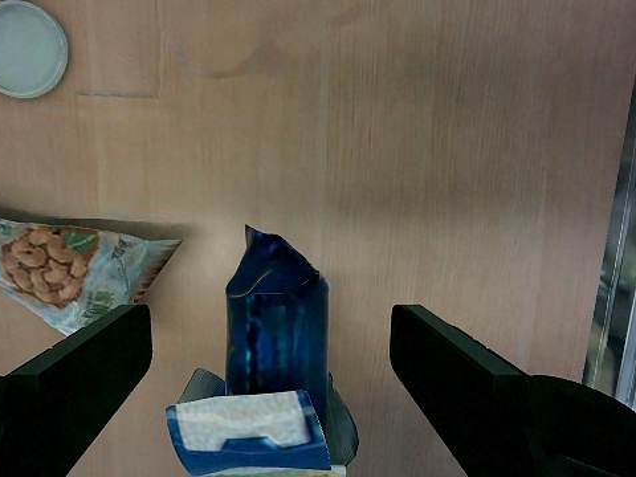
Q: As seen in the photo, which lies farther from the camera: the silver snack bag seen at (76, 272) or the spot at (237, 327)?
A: the silver snack bag seen at (76, 272)
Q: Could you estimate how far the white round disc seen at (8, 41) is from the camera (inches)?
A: 6.7in
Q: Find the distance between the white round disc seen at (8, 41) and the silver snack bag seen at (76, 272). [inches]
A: 7.6in
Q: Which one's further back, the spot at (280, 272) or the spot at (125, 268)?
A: the spot at (125, 268)
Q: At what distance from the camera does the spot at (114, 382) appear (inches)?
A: 2.3in
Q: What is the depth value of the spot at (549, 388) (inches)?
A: 1.9in
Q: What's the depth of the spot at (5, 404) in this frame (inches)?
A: 1.3in
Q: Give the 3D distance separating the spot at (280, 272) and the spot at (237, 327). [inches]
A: 1.1in
